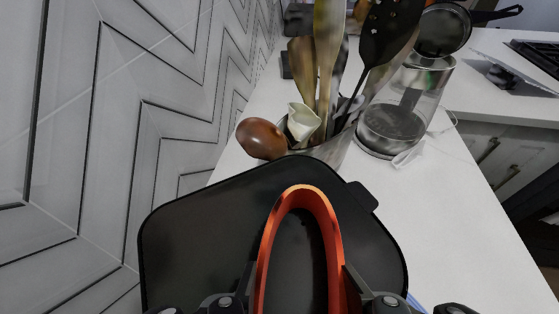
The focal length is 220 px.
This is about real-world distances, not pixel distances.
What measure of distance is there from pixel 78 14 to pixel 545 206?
1465mm

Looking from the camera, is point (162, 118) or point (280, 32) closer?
point (162, 118)

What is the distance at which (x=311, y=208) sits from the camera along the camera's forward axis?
0.159 meters

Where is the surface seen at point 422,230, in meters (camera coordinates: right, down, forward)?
(0.277, 0.143, 0.427)

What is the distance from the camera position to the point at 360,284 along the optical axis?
0.093 m

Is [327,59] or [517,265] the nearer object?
[327,59]

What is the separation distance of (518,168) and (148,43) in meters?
1.267

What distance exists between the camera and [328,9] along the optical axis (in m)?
0.325

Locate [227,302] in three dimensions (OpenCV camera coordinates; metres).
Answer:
(-0.018, 0.050, 0.076)

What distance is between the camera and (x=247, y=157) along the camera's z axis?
1.820 ft

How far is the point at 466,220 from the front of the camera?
443 mm

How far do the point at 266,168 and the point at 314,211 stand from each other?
2.35 inches

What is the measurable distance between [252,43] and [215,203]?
65.1 centimetres

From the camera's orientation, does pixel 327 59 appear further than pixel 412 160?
No

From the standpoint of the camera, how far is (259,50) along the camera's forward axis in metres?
0.784

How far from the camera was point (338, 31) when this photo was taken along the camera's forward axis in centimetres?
32.7

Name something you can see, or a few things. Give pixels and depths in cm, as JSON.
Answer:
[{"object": "varnished wooden ladle", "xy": [259, 131], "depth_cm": 26.3}, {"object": "cream utensil", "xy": [298, 121], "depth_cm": 40.4}, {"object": "black slotted utensil", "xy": [386, 35], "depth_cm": 34.8}, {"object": "wooden turner", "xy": [306, 78], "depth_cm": 39.2}, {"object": "orange ring", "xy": [329, 224], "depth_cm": 13.2}]

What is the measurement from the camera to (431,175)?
522 mm
